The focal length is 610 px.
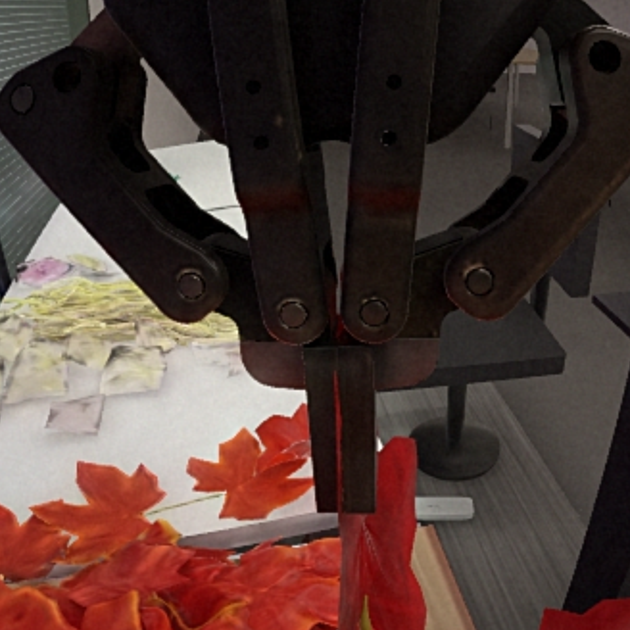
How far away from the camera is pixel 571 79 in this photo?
91 millimetres

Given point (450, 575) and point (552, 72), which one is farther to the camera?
point (450, 575)

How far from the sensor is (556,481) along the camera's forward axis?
1480 millimetres

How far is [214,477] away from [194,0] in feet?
1.549

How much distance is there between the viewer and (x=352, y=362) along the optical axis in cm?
11.1

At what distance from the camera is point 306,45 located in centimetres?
9.6

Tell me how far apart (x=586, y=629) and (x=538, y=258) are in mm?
135

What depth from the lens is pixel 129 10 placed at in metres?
0.097

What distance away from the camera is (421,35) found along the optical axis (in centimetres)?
8.8

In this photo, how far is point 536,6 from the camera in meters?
0.090

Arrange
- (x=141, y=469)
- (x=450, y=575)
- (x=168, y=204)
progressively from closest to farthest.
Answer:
(x=168, y=204), (x=450, y=575), (x=141, y=469)

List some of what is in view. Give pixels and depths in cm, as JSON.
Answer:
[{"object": "maple leaf", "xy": [312, 575], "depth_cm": 39.4}]

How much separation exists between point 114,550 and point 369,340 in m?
0.422

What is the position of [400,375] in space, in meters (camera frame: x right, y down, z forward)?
(0.016, 0.011, 0.114)

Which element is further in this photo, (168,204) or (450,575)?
(450,575)

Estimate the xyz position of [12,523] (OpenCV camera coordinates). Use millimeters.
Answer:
(-274, 176, 480)

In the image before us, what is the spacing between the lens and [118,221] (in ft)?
0.345
